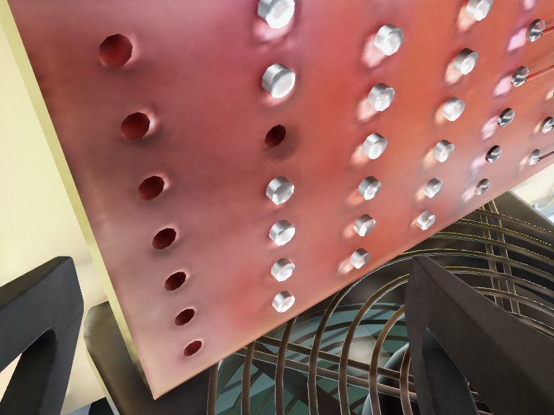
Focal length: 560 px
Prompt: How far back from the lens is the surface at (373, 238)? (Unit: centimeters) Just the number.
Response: 17.6

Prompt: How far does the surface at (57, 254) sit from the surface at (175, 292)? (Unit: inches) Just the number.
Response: 1.8

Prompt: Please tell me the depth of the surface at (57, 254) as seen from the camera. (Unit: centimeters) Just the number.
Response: 15.8

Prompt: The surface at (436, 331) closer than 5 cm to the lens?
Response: No

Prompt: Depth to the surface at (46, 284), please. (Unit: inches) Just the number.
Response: 3.9

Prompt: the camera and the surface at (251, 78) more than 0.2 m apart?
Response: No

